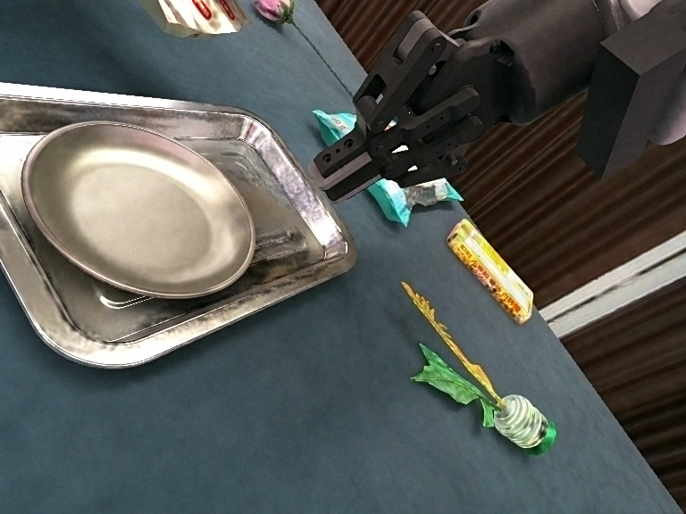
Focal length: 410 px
The silver metal plate near (188, 227) and the yellow snack packet near (485, 265) differ in depth, and the closer of them is the silver metal plate.
The vector from the silver metal plate near (188, 227) to pixel (634, 152) has a length of 0.281 m.
Measured from the camera, the pink artificial flower near (280, 14) is 0.582 m away.
The distance between the lens and pixel (6, 6) is 0.295 m.
The camera depth at pixel (634, 152) is 0.241 m.
Seen from the camera, pixel (193, 441) lies at a depth of 0.209 m.
